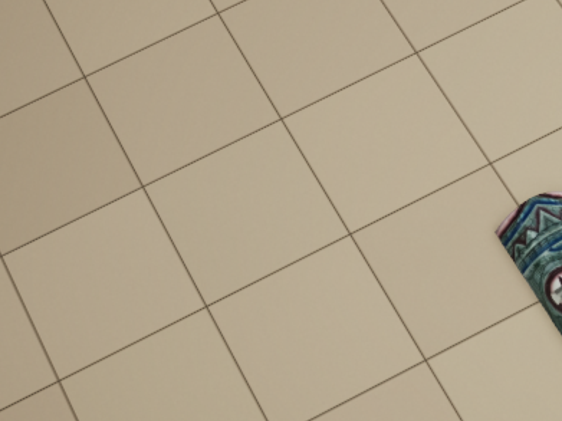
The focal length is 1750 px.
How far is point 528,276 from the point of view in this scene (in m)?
3.172

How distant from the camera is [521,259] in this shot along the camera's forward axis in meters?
3.184

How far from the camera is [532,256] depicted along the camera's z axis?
3164mm

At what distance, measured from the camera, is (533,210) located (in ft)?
10.447

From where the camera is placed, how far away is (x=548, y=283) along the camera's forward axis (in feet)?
10.281

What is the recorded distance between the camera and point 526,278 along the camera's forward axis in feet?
10.420

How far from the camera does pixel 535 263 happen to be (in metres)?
3.158
